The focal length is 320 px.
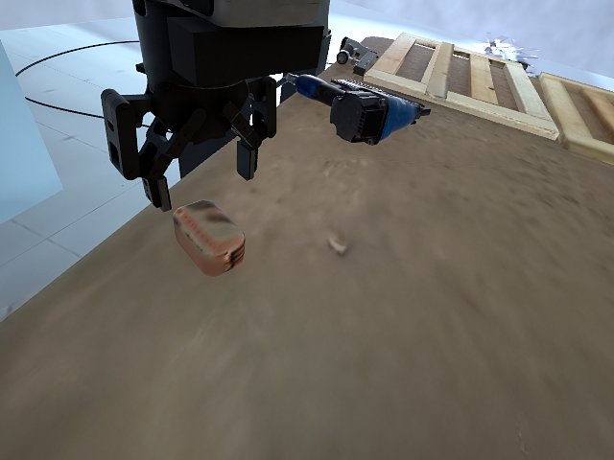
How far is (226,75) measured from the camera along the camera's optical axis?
176 millimetres

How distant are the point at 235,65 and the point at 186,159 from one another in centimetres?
75.6

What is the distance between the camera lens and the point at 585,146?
2.606 ft

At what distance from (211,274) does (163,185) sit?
11.4cm

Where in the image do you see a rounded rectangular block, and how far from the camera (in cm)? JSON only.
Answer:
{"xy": [198, 230], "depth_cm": 33.1}

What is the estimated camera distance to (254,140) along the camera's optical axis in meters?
0.310

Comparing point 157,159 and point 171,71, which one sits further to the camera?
point 157,159

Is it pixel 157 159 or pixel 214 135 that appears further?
pixel 214 135

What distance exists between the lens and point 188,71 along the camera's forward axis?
16.8 centimetres

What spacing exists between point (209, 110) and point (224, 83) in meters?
0.041

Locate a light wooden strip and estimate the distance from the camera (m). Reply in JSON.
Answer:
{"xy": [442, 65], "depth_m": 1.104}

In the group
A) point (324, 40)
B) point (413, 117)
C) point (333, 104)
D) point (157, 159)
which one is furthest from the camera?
point (324, 40)

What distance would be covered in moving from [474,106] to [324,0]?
27.50 inches

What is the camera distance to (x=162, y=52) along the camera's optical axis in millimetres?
203

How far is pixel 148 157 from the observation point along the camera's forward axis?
0.262 metres

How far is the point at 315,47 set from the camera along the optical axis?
0.681ft

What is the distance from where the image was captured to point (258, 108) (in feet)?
1.007

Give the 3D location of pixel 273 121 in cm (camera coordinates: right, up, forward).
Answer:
(-3.2, 10.6, 31.3)

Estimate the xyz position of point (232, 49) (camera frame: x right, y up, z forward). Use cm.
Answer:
(-3.9, 9.5, 16.9)
